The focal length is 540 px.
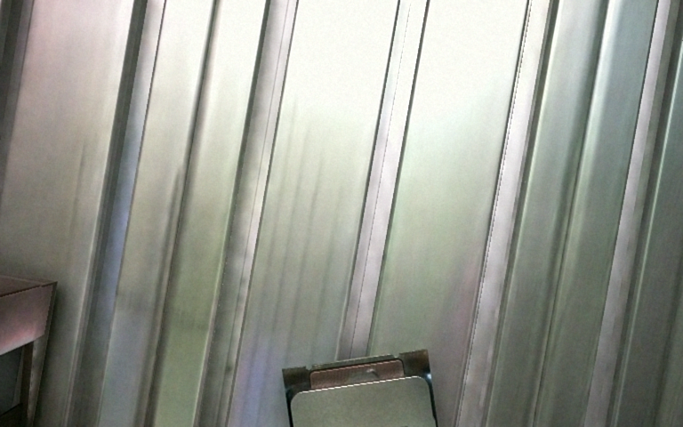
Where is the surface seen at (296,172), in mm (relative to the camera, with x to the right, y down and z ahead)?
(-14, -13, 167)

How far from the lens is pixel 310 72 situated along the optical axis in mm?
166

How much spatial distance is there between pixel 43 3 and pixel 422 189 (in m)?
0.130

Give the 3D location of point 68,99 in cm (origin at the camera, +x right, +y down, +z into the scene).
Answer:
(-8.4, -3.5, 16.6)

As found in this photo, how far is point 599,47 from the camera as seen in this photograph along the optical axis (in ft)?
0.552

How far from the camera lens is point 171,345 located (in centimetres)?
16.7

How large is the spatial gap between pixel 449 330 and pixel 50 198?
13.0cm

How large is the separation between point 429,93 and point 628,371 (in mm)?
106

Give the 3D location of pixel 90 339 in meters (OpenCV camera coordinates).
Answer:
(-0.083, 0.042, 0.179)

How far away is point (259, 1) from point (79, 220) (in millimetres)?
87

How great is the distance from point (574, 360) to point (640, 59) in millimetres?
96

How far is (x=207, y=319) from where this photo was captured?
0.548ft

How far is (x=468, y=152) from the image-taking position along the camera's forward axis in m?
0.167

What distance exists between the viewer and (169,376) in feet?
0.548

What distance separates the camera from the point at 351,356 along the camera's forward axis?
0.180 m

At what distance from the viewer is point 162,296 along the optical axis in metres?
0.167

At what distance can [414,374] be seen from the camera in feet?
0.538

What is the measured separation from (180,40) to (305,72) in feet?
0.130
